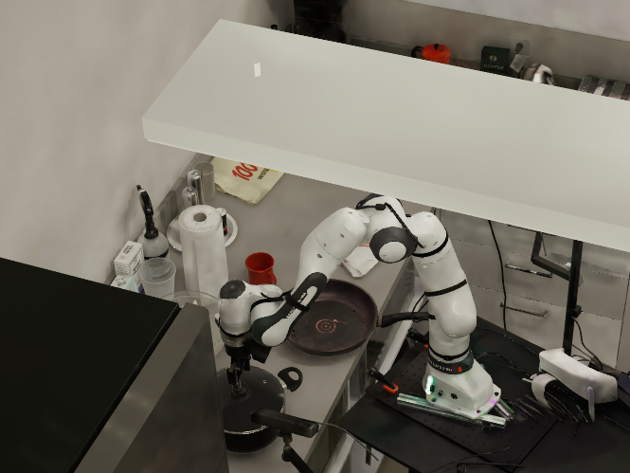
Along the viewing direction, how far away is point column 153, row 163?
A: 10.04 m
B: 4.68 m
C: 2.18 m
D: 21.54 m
B
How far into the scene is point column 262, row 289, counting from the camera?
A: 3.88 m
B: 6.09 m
A
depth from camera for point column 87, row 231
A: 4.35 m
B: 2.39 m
A
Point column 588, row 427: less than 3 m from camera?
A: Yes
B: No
B
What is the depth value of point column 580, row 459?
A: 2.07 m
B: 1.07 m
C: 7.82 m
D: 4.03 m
D
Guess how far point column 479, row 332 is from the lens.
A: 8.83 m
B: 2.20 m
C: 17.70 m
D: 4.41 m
D
